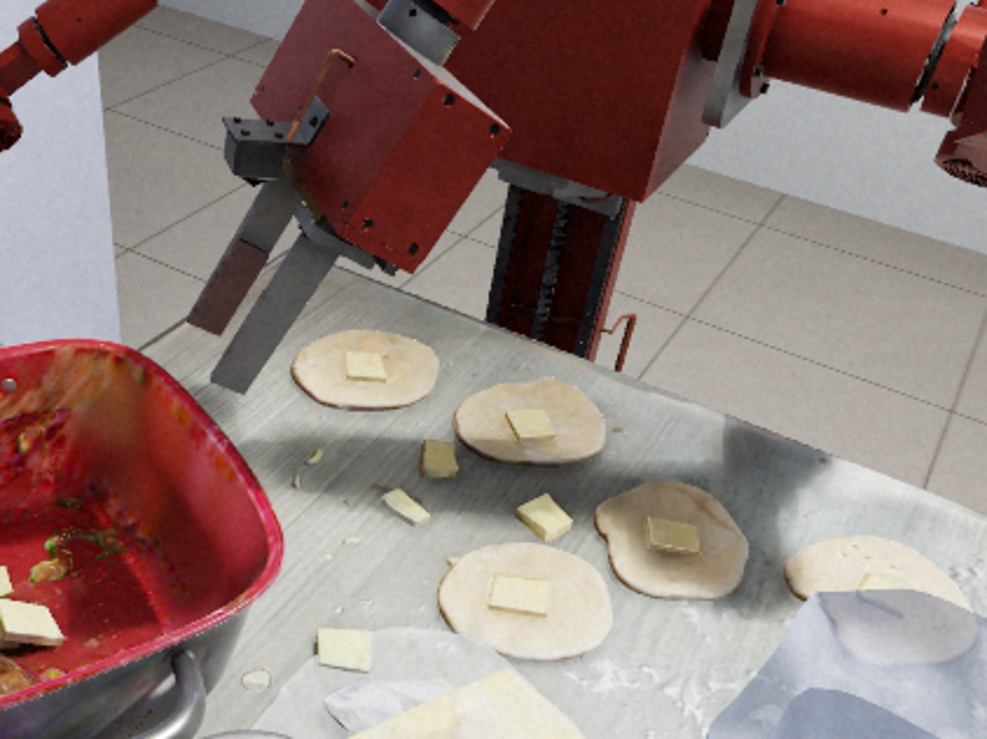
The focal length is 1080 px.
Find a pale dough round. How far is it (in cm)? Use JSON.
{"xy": [480, 426], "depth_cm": 75.7}
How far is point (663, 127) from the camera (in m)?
0.857
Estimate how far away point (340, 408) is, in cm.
76.8
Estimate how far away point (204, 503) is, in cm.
58.8
